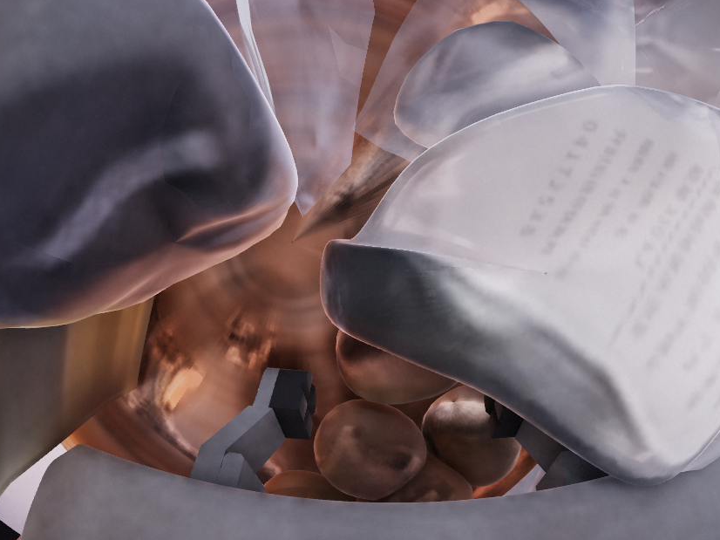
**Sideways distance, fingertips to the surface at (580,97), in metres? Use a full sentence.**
Lining my fingers up with the surface at (580,97) takes a sideways move of 0.043 m right.

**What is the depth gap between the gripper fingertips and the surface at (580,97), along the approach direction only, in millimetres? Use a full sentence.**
In the pointing direction, the distance still to close between the jaws and the surface at (580,97) is 6 mm.

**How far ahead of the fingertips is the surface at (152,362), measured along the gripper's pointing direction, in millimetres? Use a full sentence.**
Along the tool axis, the surface at (152,362) sits beyond the tool tip by 8 mm.

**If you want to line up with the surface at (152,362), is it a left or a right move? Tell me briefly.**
The surface at (152,362) lies to the gripper's left.

